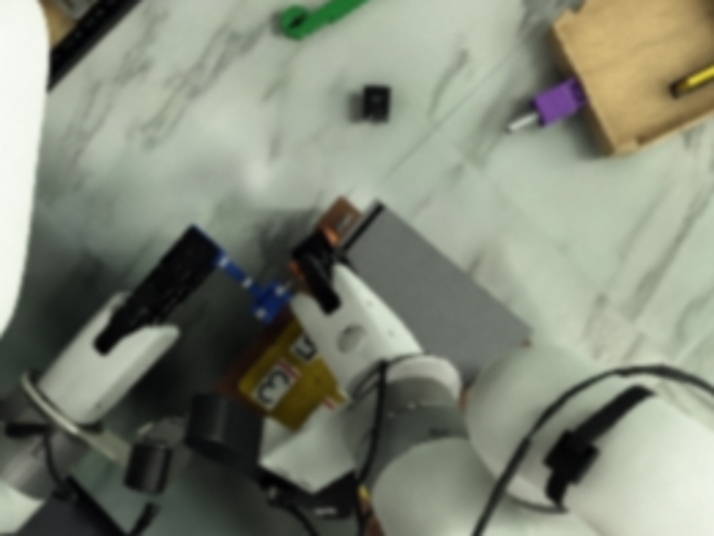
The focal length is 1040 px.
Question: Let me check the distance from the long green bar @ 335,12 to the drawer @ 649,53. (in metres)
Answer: Approx. 0.286 metres.

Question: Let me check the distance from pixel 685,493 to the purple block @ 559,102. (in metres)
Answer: Approx. 0.512 metres.

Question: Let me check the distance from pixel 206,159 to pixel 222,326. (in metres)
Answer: Approx. 0.154 metres.

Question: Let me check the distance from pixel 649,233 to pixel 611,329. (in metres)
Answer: Approx. 0.093 metres.

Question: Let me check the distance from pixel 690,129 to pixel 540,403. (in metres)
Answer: Approx. 0.513 metres.

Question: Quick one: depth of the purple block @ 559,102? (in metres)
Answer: Approx. 0.939 metres.

